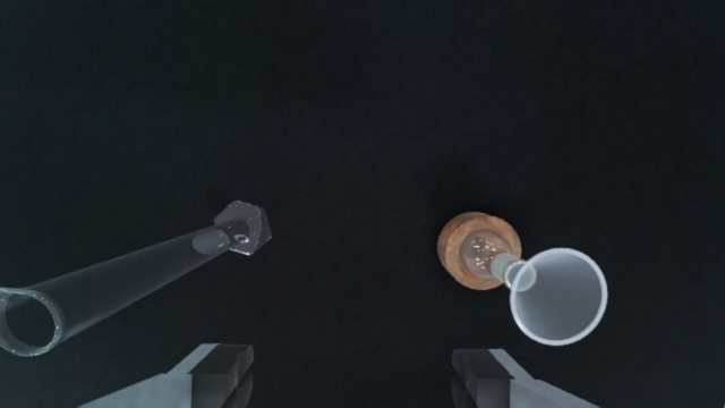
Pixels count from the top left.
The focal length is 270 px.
[INFO] est. distance the clear funnel located at (569, 297) to the round bottom flask located at (484, 255): 7.0 cm
[INFO] the round bottom flask located at (484, 255) camera depth: 24.7 cm
[INFO] the graduated cylinder located at (22, 314) distance to camera: 11.2 cm
